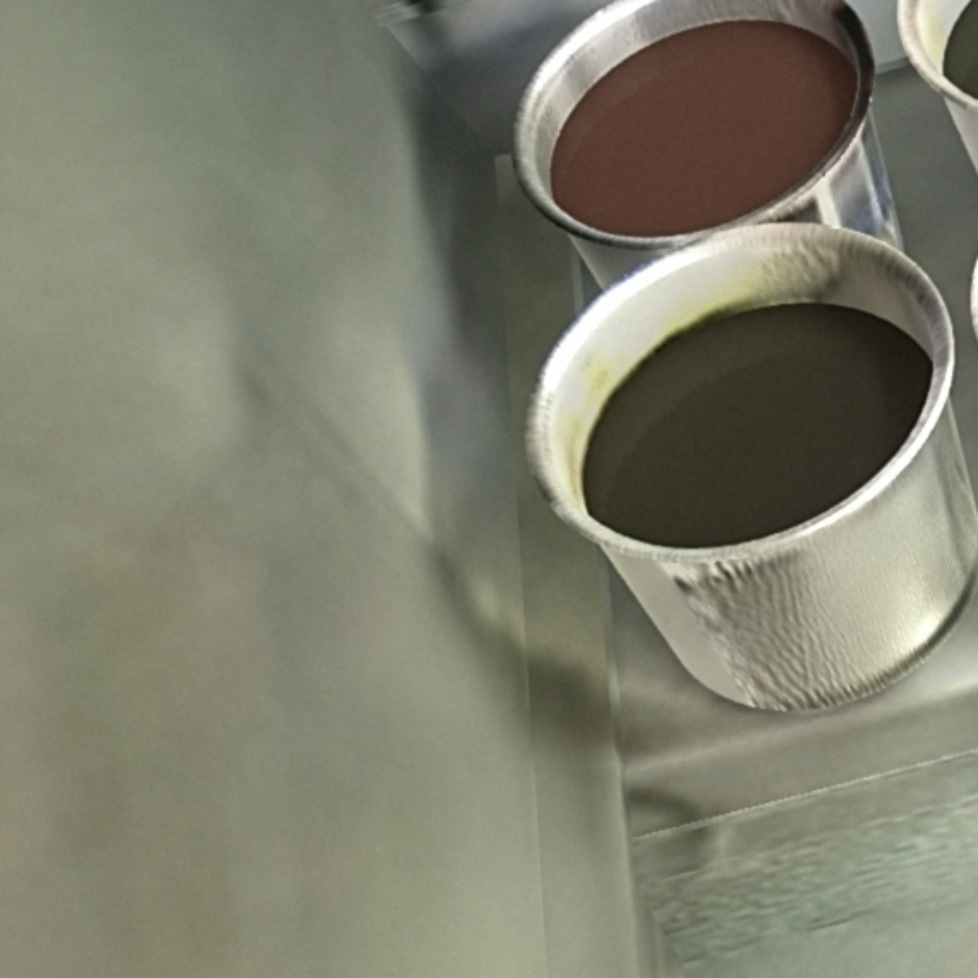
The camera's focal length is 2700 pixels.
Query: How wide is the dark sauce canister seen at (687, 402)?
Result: 15.0 centimetres.
